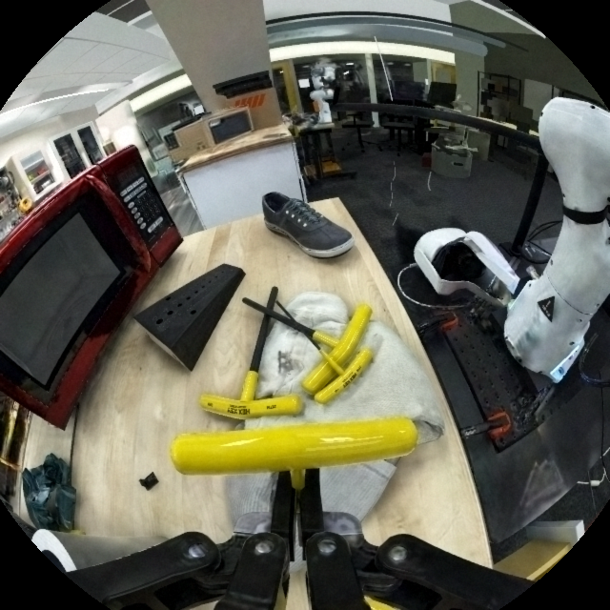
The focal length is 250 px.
The depth of the grey sneaker located at (312, 239) is forty-two centimetres.
Pixel (496, 426) sits twenty-six centimetres from the camera.
As the crow flies, pixel (363, 332) to pixel (491, 350) is twenty-eight centimetres.
The camera sees the yellow hex key located at (235, 455) at a depth of six centimetres.
The depth of the large hex key located at (348, 348) is twenty-seven centimetres.
The distance between the lens and the headset located at (471, 256) is forty-six centimetres.
Along the camera's viewing axis, the black wedge block located at (188, 310) is thirty-five centimetres out.
